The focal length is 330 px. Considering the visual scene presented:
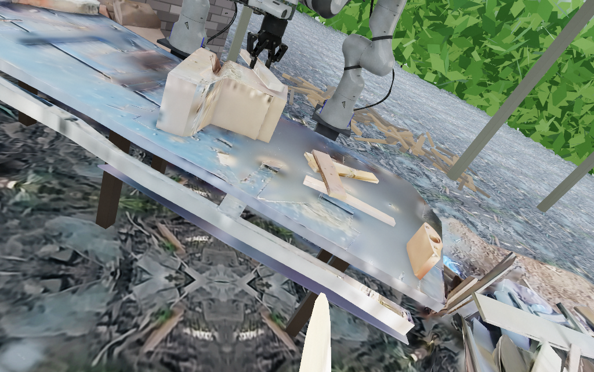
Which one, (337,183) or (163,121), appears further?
(337,183)

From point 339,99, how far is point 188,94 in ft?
2.669

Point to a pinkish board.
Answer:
(332, 181)

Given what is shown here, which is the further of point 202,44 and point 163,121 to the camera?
point 202,44

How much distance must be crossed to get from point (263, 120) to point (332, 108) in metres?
0.549

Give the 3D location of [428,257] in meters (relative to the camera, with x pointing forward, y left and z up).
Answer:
(0.863, -0.341, -0.183)

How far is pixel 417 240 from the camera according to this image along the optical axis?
93.9cm

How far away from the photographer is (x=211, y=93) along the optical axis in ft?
3.171

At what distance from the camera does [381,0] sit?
129.9cm

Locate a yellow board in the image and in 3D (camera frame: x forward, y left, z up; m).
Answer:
(359,175), at (1.224, -0.228, 0.039)

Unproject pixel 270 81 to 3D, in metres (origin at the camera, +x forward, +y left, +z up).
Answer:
(1.010, 0.080, 0.316)

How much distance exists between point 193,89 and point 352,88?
0.821 m

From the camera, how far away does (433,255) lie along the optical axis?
0.851 metres

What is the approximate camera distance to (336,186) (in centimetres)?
104.8

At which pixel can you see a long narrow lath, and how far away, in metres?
(361, 205), 1.047 metres

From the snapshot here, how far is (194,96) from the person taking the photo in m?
0.884

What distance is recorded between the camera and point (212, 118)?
1069 mm

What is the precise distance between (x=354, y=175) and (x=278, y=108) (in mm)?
364

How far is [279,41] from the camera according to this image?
3.516 ft

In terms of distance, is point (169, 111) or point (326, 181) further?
point (326, 181)
